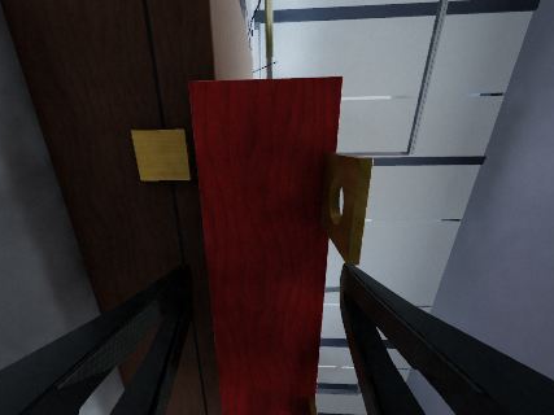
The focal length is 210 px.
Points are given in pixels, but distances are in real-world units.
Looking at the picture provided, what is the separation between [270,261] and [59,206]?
0.395 ft

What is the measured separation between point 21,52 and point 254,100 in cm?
11.6

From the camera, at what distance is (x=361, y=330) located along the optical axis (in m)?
0.084

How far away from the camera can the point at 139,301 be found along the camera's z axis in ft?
0.204

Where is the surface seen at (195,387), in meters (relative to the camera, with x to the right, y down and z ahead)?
(-0.061, 0.135, 0.152)

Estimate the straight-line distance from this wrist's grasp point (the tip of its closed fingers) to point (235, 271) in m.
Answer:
0.022

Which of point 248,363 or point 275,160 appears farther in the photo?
point 248,363

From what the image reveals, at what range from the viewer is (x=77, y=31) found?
83 millimetres

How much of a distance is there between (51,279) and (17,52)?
0.354 feet

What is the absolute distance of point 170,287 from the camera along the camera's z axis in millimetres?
74

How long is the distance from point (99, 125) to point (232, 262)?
94mm

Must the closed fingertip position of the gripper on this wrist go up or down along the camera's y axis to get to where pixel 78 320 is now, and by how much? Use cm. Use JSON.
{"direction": "down", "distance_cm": 3.6}

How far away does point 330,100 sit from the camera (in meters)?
0.063

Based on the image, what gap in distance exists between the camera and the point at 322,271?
0.079 meters

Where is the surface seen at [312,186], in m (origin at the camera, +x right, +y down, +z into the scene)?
(0.011, -0.007, 0.070)

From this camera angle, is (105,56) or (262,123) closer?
(262,123)

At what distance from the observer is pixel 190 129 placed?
0.097 metres

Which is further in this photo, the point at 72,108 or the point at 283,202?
the point at 72,108

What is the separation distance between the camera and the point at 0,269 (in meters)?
0.080

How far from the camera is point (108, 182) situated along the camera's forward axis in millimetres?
103

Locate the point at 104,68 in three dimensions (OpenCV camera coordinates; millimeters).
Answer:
(-77, -62, 88)

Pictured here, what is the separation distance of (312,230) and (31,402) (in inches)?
2.85

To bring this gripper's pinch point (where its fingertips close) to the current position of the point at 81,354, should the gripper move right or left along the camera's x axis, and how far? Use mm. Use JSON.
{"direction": "left", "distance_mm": 36}

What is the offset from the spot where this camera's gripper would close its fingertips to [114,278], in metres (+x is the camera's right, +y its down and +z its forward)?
(-0.094, 0.012, 0.024)

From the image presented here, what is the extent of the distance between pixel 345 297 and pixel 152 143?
4.43 inches
